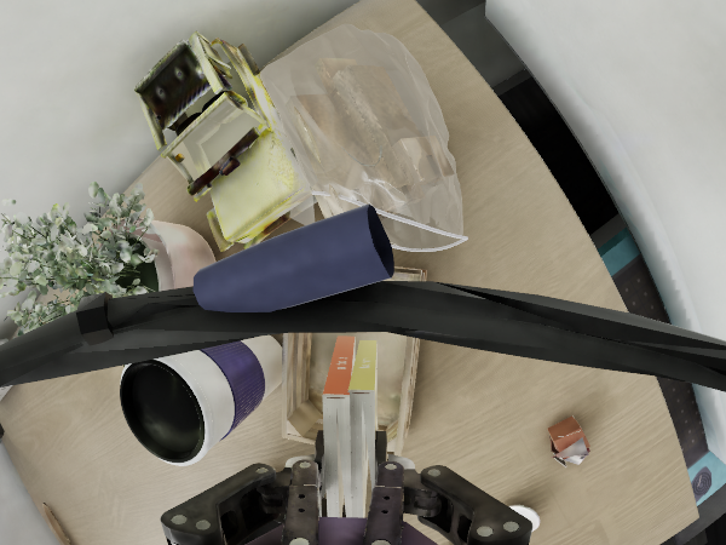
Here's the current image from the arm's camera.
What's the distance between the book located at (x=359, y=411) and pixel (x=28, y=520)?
around 39.7in
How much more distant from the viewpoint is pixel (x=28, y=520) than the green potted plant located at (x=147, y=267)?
around 8.5in
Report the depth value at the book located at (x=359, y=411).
around 6.7in
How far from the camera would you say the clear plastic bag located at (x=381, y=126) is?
around 10.5in
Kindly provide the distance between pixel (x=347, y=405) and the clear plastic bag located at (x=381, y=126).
around 7.6in
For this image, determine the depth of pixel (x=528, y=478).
around 13.3in
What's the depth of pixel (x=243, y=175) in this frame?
around 12.9in
